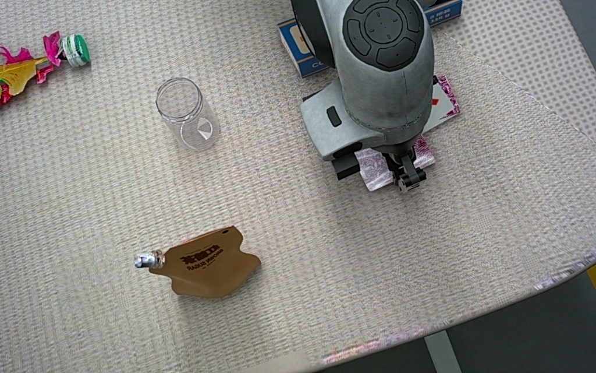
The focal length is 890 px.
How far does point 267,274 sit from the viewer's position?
105.5 cm

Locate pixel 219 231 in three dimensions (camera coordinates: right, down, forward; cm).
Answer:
(-7.8, 4.5, 88.9)

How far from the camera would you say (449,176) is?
106.6 centimetres

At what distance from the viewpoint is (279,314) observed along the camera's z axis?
1.04 meters

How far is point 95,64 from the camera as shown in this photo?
1.17 meters

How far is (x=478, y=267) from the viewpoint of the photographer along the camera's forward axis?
1029 millimetres

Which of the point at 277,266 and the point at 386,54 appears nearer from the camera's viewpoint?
the point at 386,54

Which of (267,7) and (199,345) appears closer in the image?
(199,345)

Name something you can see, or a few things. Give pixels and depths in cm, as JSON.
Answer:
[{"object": "brown spout pouch", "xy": [192, 271], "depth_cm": 93.6}, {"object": "colourful feather shuttlecock", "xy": [17, 74], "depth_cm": 114.7}, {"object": "pink patterned rectangle", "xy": [446, 87], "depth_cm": 109.7}, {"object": "clear plastic jar", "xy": [197, 118], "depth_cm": 103.0}]

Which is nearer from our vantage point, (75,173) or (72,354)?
(72,354)

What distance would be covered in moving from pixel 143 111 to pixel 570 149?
531mm

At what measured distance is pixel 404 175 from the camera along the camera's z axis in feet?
3.17

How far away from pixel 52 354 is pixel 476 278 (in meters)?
0.51

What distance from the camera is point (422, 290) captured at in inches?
40.50

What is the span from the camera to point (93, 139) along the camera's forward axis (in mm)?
1133

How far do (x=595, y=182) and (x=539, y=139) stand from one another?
8.1 cm

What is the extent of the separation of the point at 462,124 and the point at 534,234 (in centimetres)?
15.9

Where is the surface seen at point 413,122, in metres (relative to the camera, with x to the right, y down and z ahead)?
(0.111, -0.061, 0.855)
